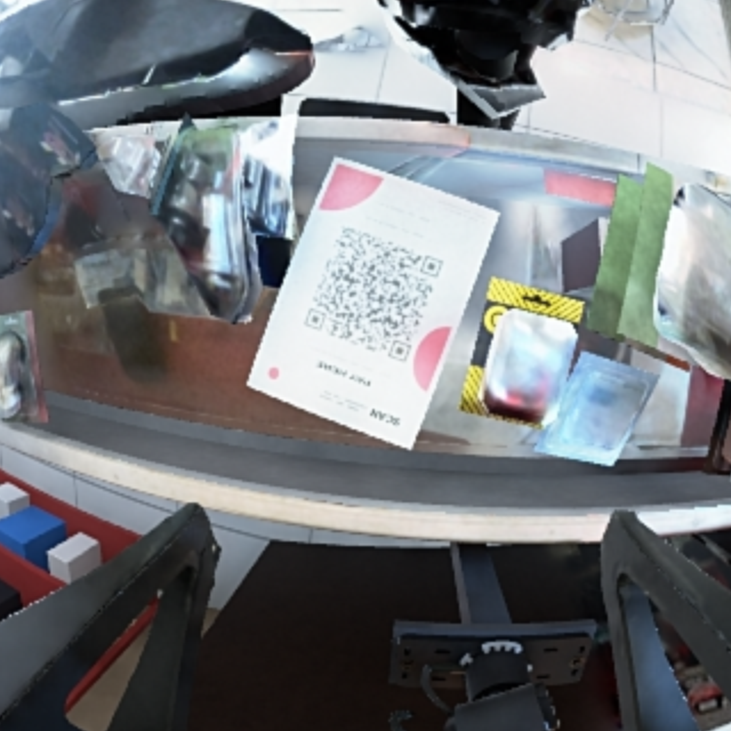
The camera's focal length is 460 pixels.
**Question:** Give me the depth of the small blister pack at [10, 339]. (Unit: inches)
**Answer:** about 16.4in

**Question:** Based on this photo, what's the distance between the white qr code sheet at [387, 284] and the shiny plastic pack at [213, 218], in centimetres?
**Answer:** about 15.7cm

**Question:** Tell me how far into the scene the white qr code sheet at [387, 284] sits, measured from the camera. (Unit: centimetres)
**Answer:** about 38.4cm

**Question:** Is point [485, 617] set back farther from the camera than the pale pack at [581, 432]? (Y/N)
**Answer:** Y

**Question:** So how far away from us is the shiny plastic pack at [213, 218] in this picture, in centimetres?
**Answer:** about 34.8cm

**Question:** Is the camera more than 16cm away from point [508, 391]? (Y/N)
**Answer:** Y

